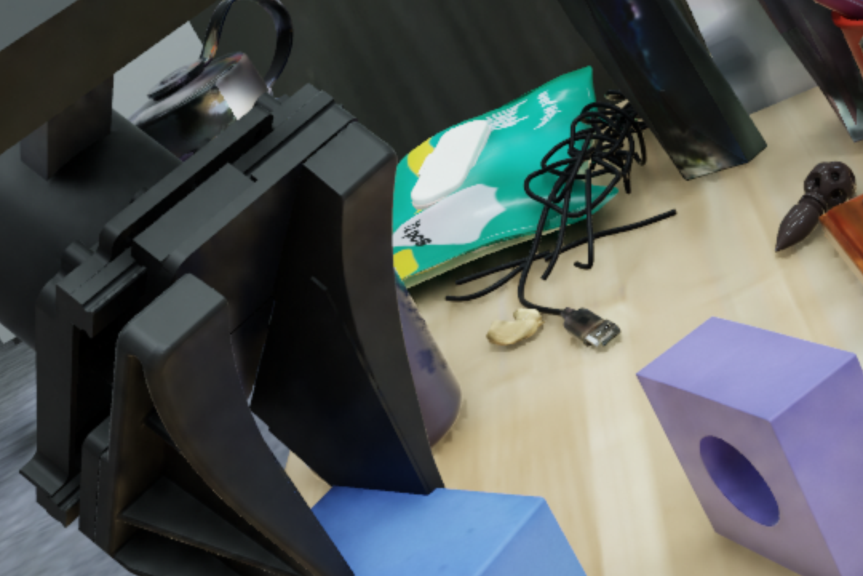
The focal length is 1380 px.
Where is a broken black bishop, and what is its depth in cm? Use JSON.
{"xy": [838, 181], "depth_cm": 66.6}
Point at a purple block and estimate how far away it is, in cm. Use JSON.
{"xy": [820, 450], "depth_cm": 42.9}
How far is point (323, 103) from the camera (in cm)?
30.8
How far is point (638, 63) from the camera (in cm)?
75.5
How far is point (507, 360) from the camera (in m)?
0.730
